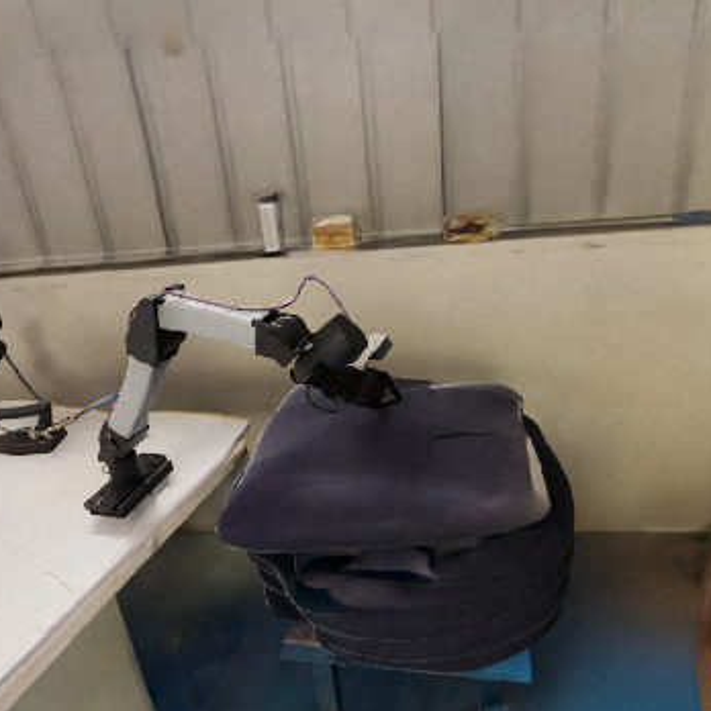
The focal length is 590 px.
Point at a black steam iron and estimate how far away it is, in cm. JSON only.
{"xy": [45, 434], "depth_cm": 145.1}
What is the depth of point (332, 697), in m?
1.180
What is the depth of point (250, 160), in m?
1.790
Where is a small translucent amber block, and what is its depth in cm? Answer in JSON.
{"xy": [466, 225], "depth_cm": 174.2}
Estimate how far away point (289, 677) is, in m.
1.696
